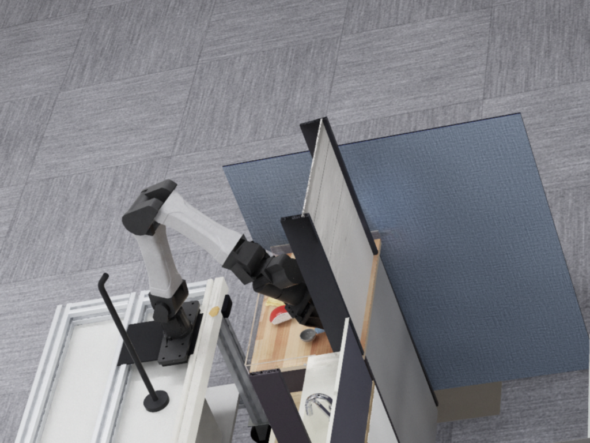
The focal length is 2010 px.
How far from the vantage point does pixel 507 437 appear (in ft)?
15.878

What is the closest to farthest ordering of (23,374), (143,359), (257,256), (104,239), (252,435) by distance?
1. (257,256)
2. (143,359)
3. (252,435)
4. (23,374)
5. (104,239)

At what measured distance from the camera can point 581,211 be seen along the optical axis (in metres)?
5.419

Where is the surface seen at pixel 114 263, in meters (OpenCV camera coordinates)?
(-0.530, 0.124, 5.910)

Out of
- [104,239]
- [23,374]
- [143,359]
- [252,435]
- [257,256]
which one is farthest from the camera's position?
[104,239]

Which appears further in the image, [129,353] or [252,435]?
[252,435]

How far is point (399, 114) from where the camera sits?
604.9 centimetres

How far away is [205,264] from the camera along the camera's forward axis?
5.766 meters

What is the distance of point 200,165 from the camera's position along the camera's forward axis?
6.174m

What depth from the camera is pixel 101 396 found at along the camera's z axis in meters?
4.649

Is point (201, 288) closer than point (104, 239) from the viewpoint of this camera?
Yes

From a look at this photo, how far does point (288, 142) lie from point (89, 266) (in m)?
0.719

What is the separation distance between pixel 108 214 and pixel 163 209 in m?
1.813

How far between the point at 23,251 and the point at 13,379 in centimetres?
59.6

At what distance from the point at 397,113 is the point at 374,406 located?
1.795m

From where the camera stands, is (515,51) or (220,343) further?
(515,51)

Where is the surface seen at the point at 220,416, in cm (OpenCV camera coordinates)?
(-18.1, 47.8, 492.8)

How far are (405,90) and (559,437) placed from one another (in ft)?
5.436

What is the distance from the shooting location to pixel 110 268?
19.352 ft

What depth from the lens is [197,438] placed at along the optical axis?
15.421ft

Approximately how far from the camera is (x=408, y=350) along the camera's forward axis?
15.739 feet

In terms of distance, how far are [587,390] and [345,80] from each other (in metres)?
1.735

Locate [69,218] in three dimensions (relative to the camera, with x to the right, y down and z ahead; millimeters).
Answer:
(-692, -10, 6172)
